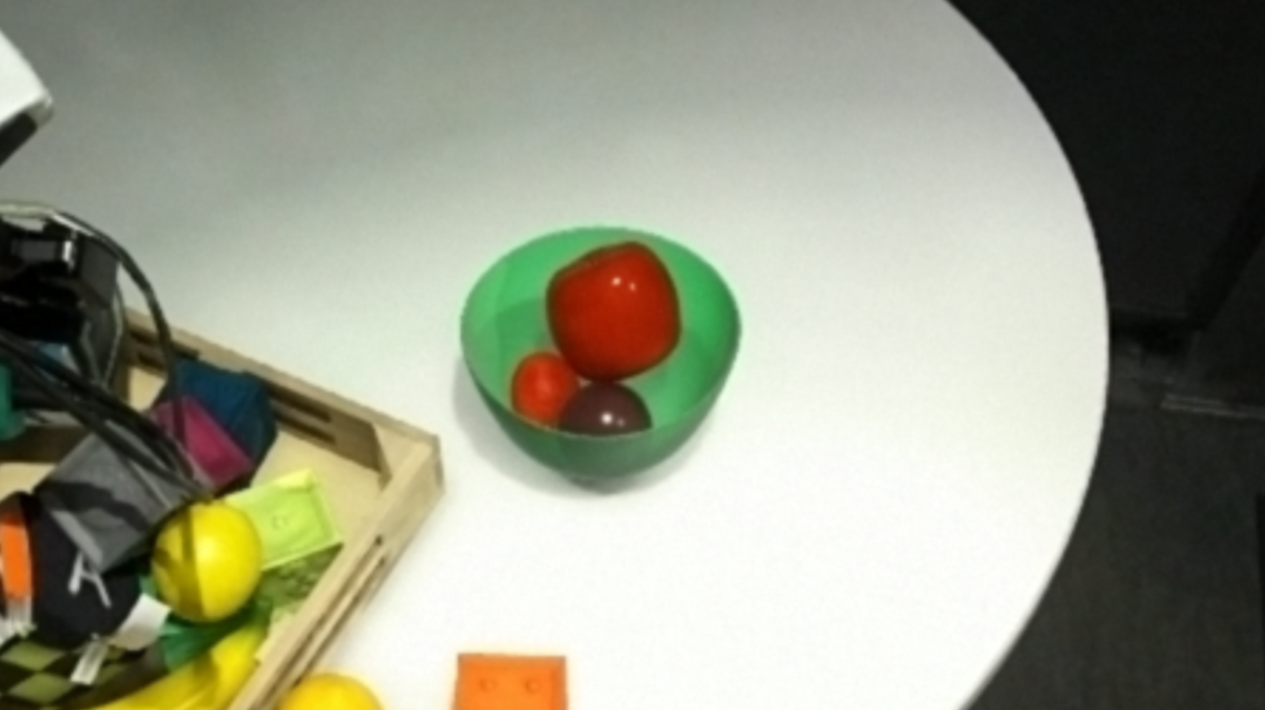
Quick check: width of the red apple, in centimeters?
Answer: 7.4
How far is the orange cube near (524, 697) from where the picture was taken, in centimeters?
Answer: 73.8
